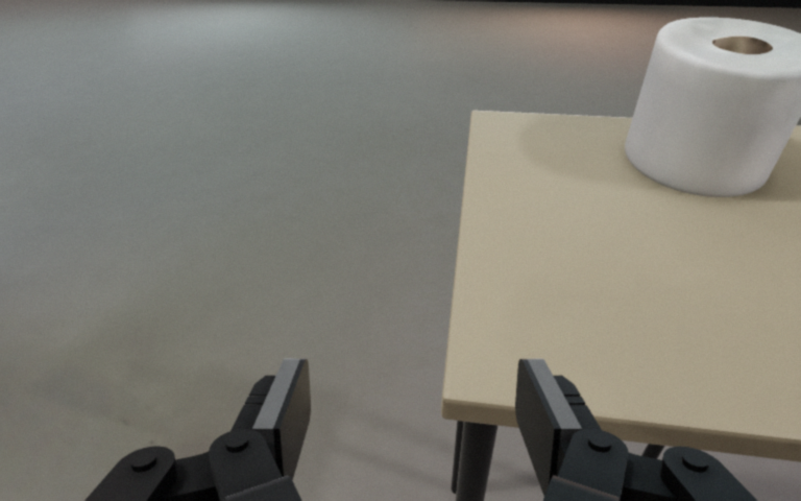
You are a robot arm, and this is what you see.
Q: Give the lateral move that would center the gripper on the toilet paper roll. (in millimeters)
A: 227mm right
Q: Estimate the gripper-frame move that brings the fingertips to point (680, 101). (in millimeters)
A: 205mm right, 79mm up, 263mm forward
Q: For point (783, 225), what's the left/right correction for the gripper in millimeters?
A: 281mm right
Q: Would the gripper have to move left or right to meet point (611, 269)?
A: right
Q: Tell me how much farther the gripper must advance to line up with the toilet paper roll. (in millimeters)
A: 238mm
Q: How far forward must the end effector still travel before its fingertips draw level with point (611, 269) in millimeters?
A: 195mm
